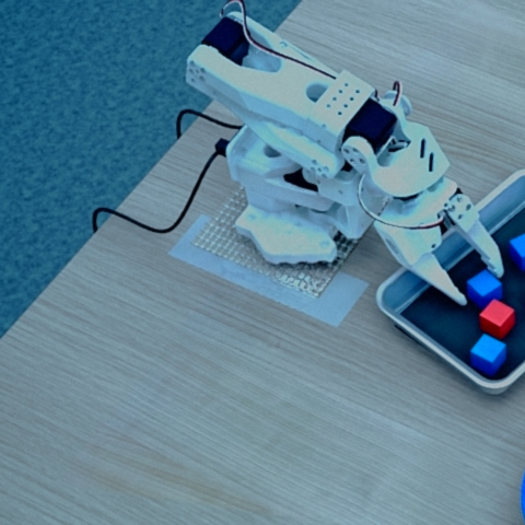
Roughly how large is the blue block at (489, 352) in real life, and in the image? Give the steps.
Actual size ~ 2.6 cm
Edges: (480, 369), (496, 340)
Apparent size = sqrt((496 - 480)**2 + (369 - 340)**2) = 33 px
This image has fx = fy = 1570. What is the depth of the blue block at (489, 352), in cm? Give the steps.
Depth = focal length * actual size / apparent size = 1570 * 2.6 / 33 = 123.7 cm
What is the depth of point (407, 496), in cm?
114.8
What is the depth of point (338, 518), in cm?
114.1
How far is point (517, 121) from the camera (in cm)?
137.3
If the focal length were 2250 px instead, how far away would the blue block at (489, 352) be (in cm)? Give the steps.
Depth = focal length * actual size / apparent size = 2250 * 2.6 / 33 = 177.3 cm
